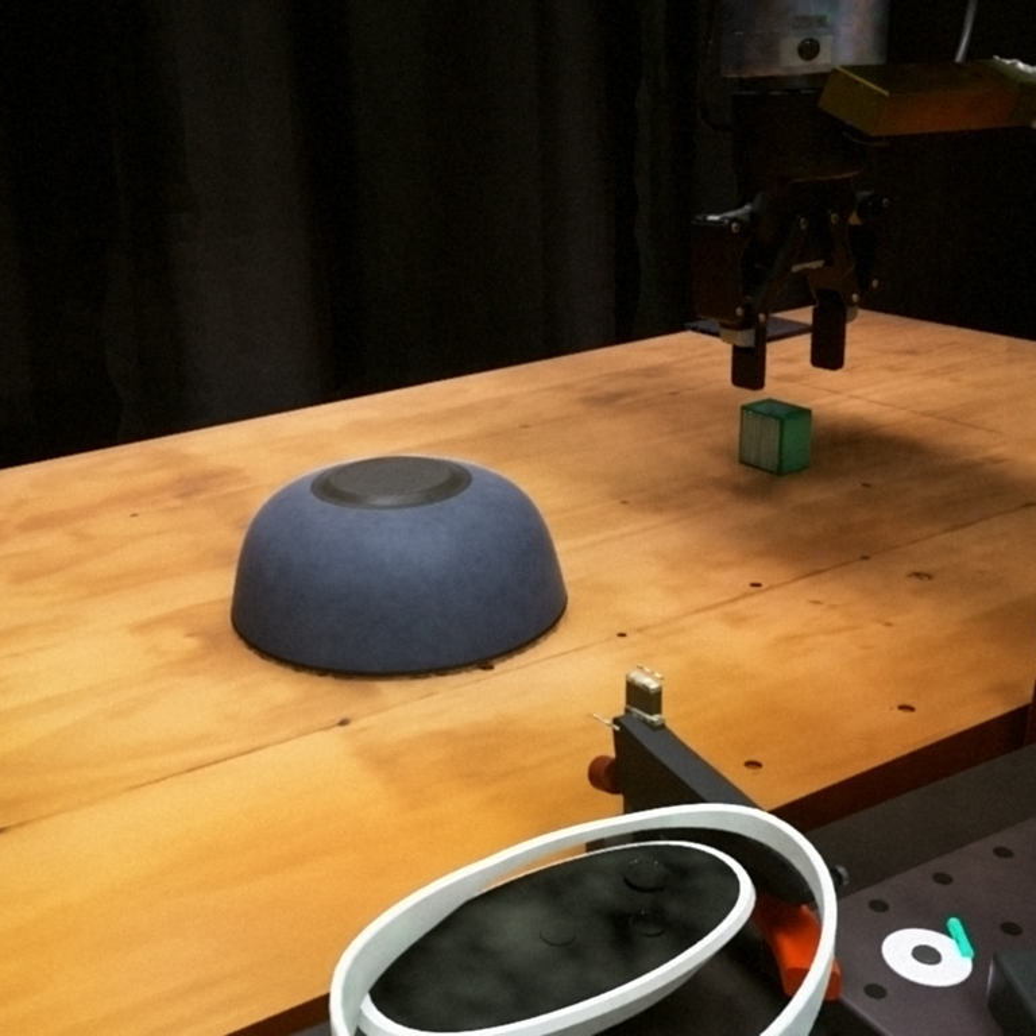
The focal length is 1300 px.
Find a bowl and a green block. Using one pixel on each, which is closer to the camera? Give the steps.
Bowl: at (462, 551), depth ≈ 58.6 cm
Green block: at (781, 448), depth ≈ 79.2 cm
Depths: 58.6 < 79.2
Answer: bowl
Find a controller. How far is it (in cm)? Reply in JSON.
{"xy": [522, 957], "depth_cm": 31.9}
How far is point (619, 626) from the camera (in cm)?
61.9
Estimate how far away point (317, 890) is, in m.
0.444
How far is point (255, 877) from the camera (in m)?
0.453
